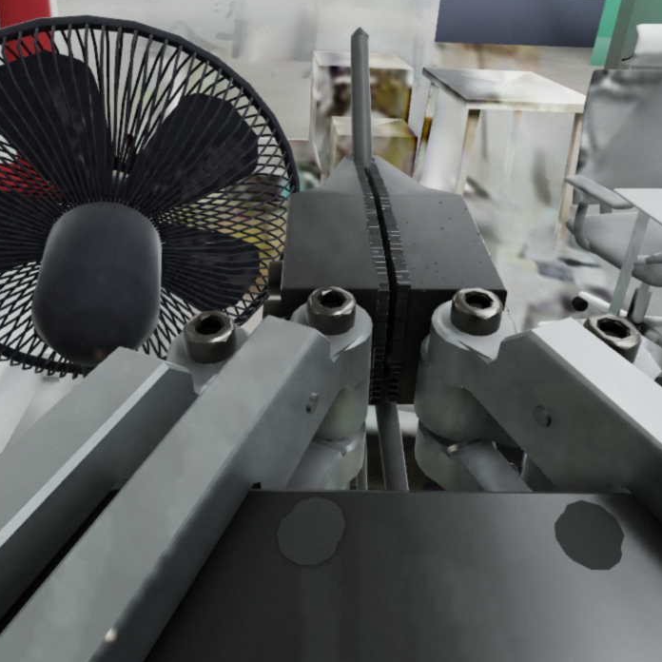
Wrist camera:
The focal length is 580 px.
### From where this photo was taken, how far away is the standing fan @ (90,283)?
20.0 inches, roughly.

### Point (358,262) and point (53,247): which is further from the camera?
Point (53,247), I'd say.

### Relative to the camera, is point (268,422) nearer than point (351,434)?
Yep

